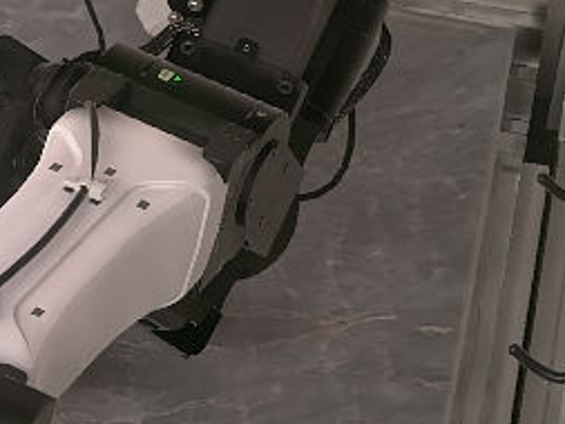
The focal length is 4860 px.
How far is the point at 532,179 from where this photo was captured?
2071 millimetres

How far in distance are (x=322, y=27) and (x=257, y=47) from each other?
3.0 cm

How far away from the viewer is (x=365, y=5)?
71.39 inches

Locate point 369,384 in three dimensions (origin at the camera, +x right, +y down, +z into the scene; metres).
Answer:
(0.035, 0.070, 1.980)

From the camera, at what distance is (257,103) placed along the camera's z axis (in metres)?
1.733

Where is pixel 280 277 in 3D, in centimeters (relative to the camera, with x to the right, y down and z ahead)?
(-0.1, 2.7, 201.0)

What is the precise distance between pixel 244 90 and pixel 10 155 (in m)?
0.129

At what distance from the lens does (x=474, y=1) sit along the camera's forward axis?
212.3 cm

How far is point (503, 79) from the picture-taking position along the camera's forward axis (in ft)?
6.840

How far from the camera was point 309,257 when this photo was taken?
2.017 metres

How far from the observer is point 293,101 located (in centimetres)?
177.9

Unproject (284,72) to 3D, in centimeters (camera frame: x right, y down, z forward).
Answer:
(0.1, -5.1, 178.2)

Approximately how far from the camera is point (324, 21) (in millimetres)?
1802

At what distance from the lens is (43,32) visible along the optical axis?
81.85 inches
